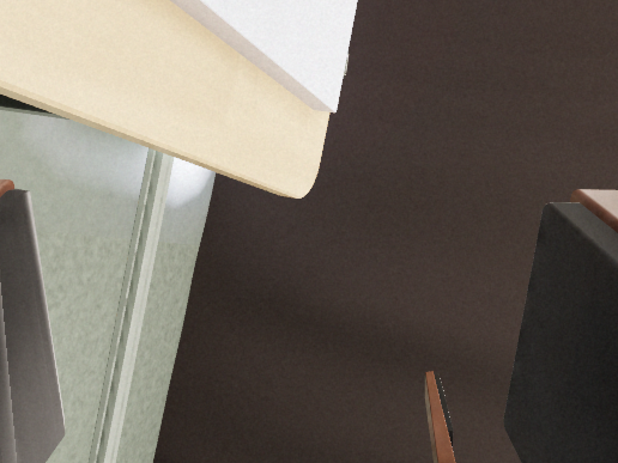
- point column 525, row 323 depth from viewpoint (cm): 6.8
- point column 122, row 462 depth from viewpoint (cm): 144.0
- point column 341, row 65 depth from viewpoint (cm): 54.3
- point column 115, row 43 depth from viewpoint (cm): 30.9
